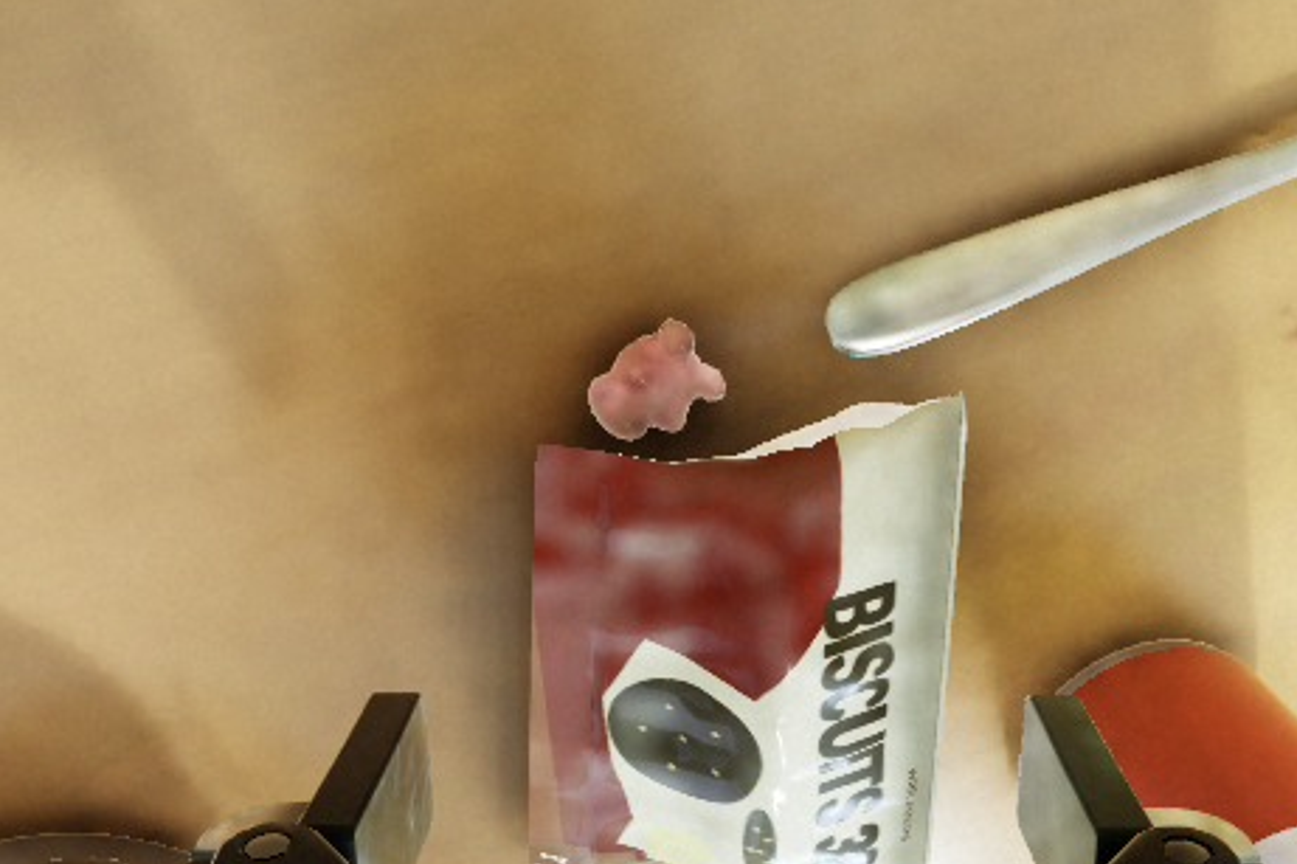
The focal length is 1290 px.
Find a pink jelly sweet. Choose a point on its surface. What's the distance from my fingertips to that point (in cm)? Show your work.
Where the fingertips would meet: pixel (725, 713), depth ≈ 19.9 cm
Pink jelly sweet: pixel (671, 378), depth ≈ 20.3 cm
Ahead = object depth - fingertip depth = 20.3 - 19.9 = 0.4 cm
Right of the fingertips ≈ -0.8 cm
Down from the fingertips ≈ -5.2 cm
Straight-line distance = √(ahead² + right² + down²) = √(0.4² + (-0.8)² + (-5.2)²) = 5.3 cm
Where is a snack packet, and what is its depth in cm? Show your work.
Position in the image: (716, 716)
Edge pixels: (531, 639), (947, 668)
Apparent size = √((947 - 531)² + (668 - 639)²) = 417 px
True size ≈ 6.8 cm
Distance from the camera = focal length · true size / apparent size = 1290 · 6.8 / 417 = 21.0 cm
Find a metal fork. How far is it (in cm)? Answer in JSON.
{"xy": [986, 277], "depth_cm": 20.8}
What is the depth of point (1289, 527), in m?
0.247
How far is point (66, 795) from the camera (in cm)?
22.6
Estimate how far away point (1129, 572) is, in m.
0.245
